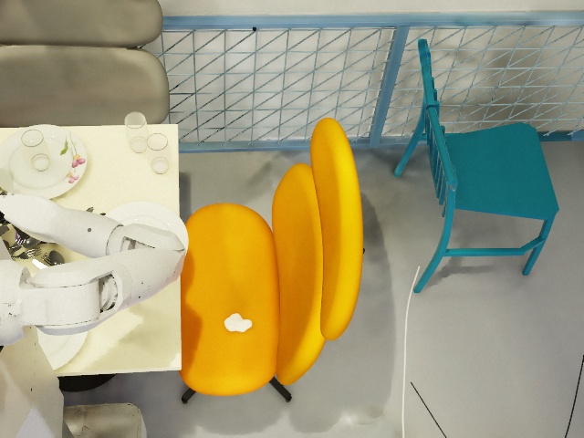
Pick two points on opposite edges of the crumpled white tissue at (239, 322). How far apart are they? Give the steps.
Actual size ≈ 8.4 cm
Edge pixels: (224, 321), (251, 323)
Size in pixels = √((251 − 224)² + (323 − 321)²) = 27 px
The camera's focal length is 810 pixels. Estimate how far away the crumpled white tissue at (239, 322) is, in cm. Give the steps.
Distance from the camera = focal length × actual size / size in pixels = 810 × 8.4 / 27 = 252.0 cm
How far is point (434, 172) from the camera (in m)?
2.910
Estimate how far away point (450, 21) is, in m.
2.865
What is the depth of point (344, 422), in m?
2.874
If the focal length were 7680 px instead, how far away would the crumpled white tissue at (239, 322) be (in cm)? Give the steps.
Distance from the camera = focal length × actual size / size in pixels = 7680 × 8.4 / 27 = 2389.3 cm
